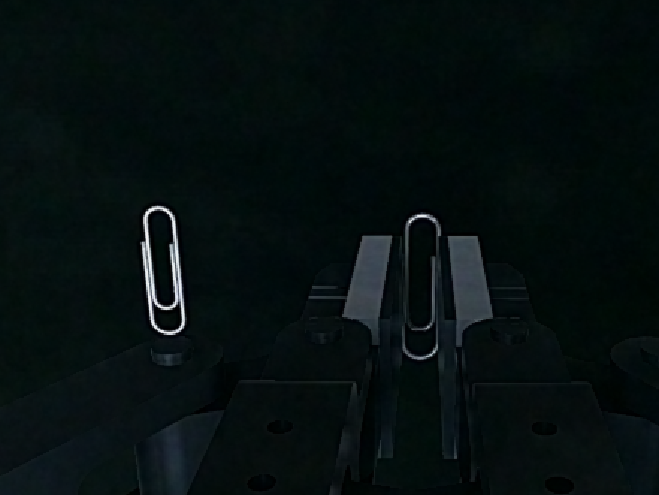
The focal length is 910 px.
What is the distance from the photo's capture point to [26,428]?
99mm

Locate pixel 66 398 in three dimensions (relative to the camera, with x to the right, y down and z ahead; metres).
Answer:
(-0.029, 0.017, 0.105)

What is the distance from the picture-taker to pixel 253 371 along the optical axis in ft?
0.39

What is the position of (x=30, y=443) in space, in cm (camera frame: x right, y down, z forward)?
(-3.0, 2.0, 9.6)

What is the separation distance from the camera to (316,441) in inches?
3.32

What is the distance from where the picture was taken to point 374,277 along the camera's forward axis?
137 mm

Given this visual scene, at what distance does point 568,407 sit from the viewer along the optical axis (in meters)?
0.09

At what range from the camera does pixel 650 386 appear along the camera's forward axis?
101 millimetres

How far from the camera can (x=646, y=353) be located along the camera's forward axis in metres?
0.10

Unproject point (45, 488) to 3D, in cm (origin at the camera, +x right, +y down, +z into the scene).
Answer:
(-2.8, 2.4, 9.5)

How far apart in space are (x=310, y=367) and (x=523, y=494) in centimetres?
3.9

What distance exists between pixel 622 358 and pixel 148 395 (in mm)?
56

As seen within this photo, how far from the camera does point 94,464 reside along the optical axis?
100 mm

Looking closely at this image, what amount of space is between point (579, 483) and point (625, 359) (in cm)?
3.5

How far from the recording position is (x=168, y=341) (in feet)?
0.37
